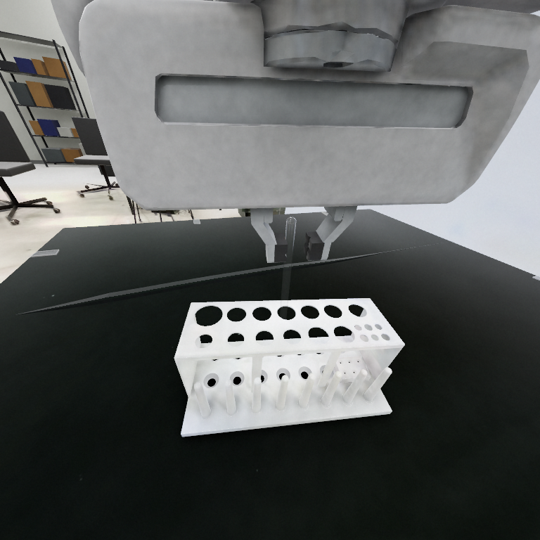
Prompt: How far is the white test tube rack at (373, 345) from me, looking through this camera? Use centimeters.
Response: 19.9 centimetres

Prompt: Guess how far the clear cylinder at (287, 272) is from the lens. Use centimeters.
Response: 18.2 centimetres

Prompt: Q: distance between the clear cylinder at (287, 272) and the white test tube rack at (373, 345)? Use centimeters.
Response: 11.7 centimetres

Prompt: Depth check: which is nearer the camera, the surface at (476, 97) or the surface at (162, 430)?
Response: The surface at (476, 97)

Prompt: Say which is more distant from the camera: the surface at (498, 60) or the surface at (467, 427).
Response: The surface at (467, 427)

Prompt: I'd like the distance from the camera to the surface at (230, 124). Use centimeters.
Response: 8.8 centimetres

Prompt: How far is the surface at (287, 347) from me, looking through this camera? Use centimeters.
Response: 19.0 centimetres

